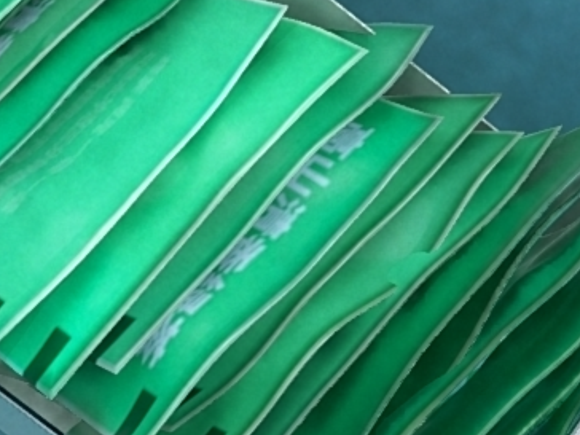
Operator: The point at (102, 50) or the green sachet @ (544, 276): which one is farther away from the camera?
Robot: The point at (102, 50) is farther.
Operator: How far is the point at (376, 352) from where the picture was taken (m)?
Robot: Approximately 0.172 metres.
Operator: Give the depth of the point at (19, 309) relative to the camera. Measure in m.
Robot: Maybe 0.174 metres.
